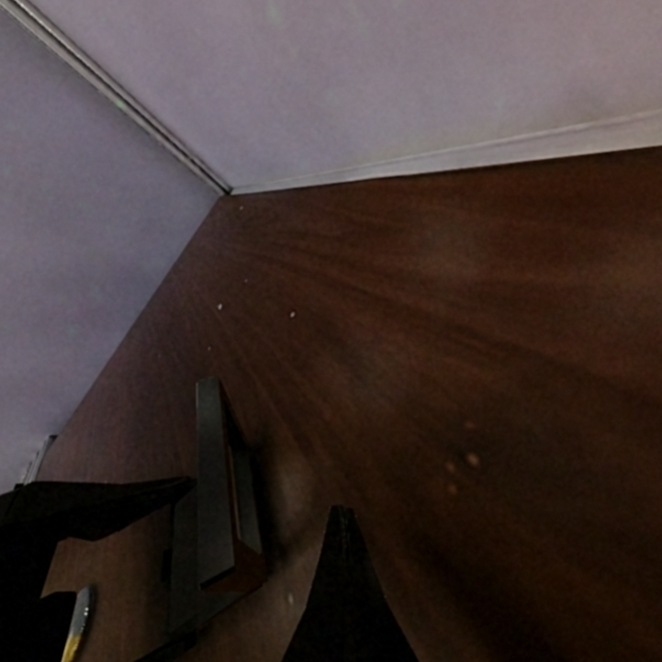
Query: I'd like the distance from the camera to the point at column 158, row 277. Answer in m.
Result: 0.586 m
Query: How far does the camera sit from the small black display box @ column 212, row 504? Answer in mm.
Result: 73 mm
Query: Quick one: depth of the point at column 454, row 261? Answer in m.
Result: 0.121 m
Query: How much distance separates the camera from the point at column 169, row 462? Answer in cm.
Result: 20.9 cm
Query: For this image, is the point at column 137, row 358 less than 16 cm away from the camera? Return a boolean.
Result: false
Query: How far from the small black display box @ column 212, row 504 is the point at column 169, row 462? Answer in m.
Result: 0.183 m
